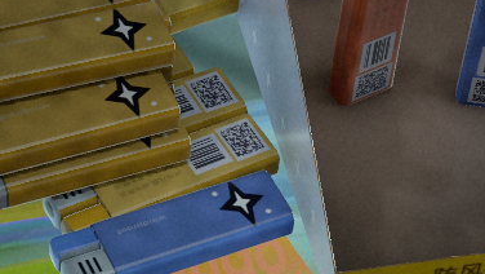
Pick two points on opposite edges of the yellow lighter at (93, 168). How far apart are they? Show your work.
Real size ≈ 1.1 cm
Endpoints: (89, 152), (98, 183)
Size in pixels = √((98 - 89)² + (183 - 152)²) = 32 px
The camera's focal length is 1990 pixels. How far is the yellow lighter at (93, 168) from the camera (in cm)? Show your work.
Depth = focal length × real size / size in pixels = 1990 × 1.1 / 32 = 68.4 cm
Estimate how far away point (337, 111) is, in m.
0.739
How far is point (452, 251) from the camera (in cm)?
69.9
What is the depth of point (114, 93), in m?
0.685
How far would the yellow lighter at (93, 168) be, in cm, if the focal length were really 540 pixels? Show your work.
Depth = focal length × real size / size in pixels = 540 × 1.1 / 32 = 18.6 cm
